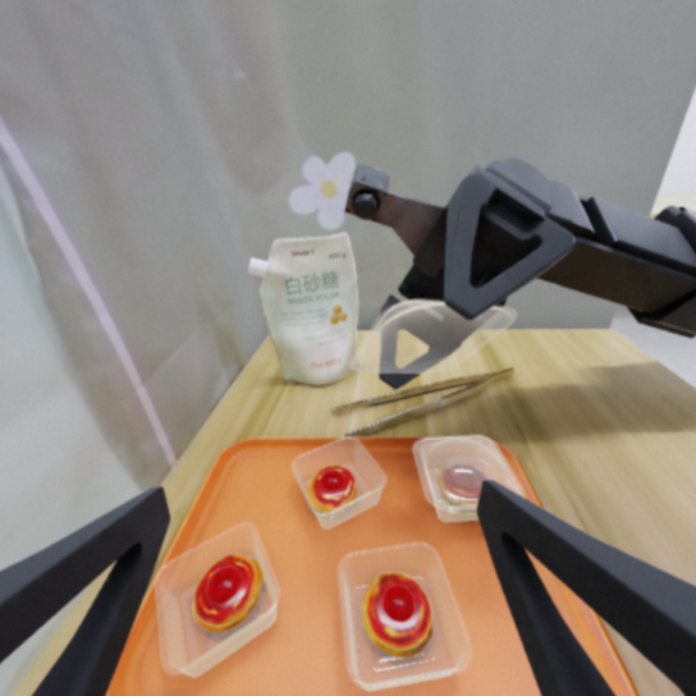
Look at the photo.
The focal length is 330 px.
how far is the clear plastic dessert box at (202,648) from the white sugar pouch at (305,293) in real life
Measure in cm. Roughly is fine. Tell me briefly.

Around 34 cm.

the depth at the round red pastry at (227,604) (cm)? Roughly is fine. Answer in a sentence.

It's roughly 20 cm from the lens.

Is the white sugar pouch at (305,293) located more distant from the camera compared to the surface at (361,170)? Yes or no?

Yes.

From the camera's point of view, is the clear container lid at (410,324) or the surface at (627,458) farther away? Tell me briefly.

The surface at (627,458).

